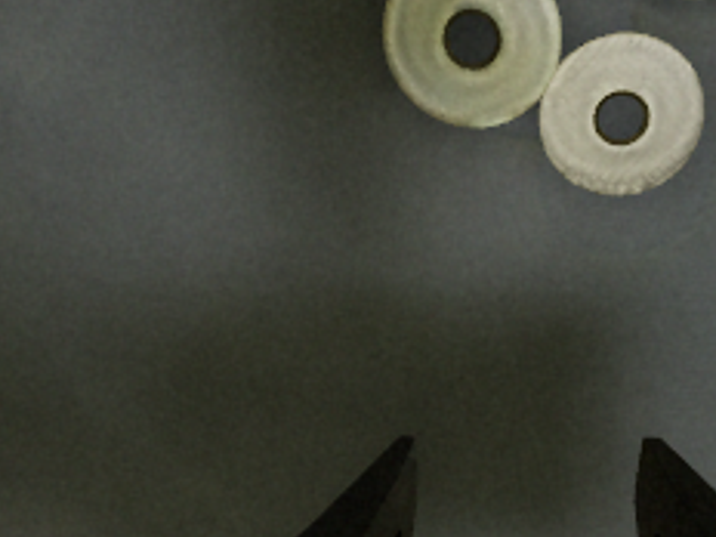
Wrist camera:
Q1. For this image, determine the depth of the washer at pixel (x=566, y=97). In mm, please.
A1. It's roughly 108 mm from the lens.

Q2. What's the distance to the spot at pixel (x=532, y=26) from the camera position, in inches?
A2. Around 4.1 in.

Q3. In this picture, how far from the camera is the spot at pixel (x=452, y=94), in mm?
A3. The depth is 114 mm.

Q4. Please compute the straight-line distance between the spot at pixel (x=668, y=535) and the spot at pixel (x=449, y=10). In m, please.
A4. Just about 0.091 m.

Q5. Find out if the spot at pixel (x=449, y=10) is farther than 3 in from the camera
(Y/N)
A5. Y

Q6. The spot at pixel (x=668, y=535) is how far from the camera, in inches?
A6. 3.2 in or so.

